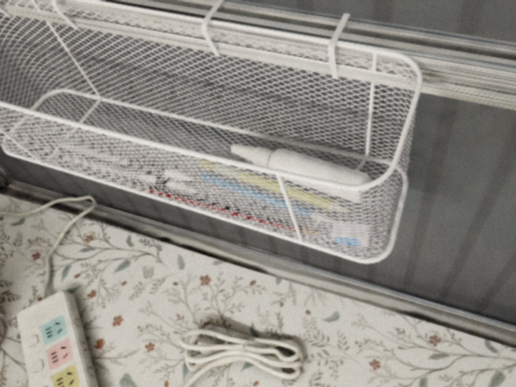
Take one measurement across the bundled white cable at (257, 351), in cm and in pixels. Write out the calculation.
Physical span: about 17.4 cm
Opposite edges: (181, 345), (303, 356)
Span in pixels = sqrt((303 - 181)^2 + (356 - 345)^2) = 122 px
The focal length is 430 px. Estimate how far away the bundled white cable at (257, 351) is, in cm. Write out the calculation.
Depth = focal length * physical span / span in pixels = 430 * 17.4 / 122 = 61.3 cm
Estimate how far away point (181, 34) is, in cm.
33.2
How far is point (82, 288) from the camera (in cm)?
72.0
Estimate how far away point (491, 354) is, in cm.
61.3
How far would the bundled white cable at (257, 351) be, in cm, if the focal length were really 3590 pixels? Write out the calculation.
Depth = focal length * physical span / span in pixels = 3590 * 17.4 / 122 = 512.0 cm
